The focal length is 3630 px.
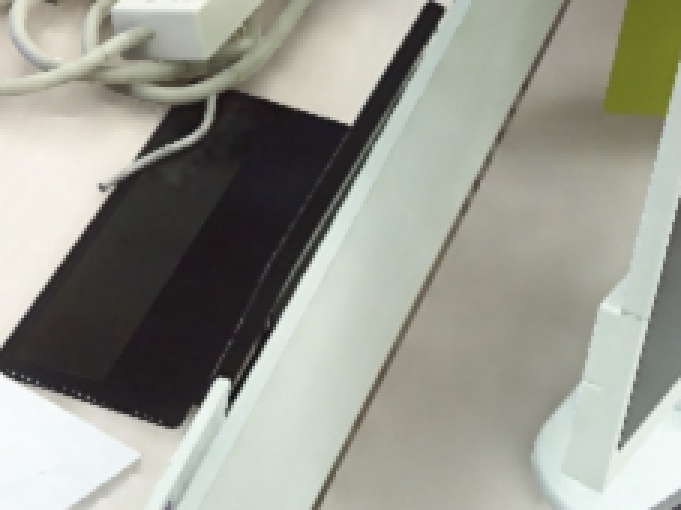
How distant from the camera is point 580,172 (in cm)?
166.4

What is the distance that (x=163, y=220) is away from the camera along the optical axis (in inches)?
62.07

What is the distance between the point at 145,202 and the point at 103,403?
0.476ft

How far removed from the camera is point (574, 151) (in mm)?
1677

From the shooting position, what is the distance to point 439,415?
149.9cm

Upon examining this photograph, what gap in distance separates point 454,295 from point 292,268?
6.31 inches

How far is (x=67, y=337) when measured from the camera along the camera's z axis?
149.8 cm

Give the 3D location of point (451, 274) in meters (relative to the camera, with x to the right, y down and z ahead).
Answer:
(0.048, 0.008, 1.582)

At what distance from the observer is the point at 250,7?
66.00 inches

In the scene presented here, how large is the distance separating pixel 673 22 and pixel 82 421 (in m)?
0.371

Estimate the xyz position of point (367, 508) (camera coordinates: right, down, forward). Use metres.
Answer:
(0.011, 0.101, 1.443)

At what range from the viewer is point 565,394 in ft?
5.000

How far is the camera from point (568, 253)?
5.279 ft

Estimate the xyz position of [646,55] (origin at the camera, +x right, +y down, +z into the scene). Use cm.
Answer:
(14.0, -9.2, 167.0)

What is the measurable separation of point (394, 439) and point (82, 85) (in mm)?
273

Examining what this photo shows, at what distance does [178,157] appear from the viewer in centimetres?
161.8
